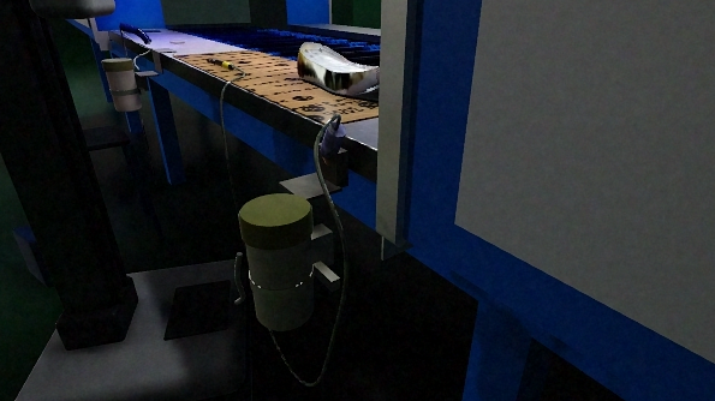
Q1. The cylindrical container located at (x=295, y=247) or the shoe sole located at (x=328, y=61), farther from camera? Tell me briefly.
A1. The shoe sole is the more distant one.

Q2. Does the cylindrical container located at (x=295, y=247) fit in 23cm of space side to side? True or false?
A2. True.

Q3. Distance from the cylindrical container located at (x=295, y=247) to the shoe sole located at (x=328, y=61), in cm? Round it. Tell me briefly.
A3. That's roughly 46cm.

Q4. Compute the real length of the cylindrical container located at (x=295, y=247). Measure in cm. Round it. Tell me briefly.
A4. 15cm end to end.

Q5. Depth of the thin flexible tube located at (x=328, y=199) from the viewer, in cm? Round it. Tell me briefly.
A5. Approximately 35cm.

